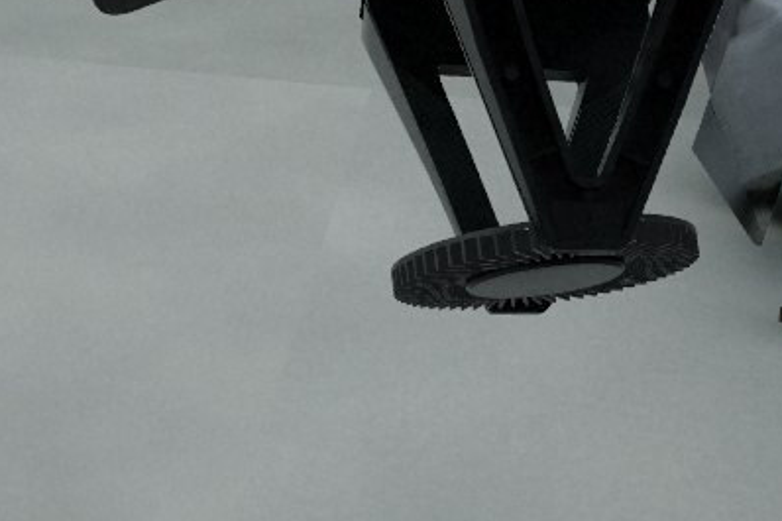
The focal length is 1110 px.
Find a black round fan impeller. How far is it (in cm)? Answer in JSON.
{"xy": [448, 276], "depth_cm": 20.0}
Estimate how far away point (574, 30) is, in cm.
25.6
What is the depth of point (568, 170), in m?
0.183
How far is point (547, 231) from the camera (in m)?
0.183
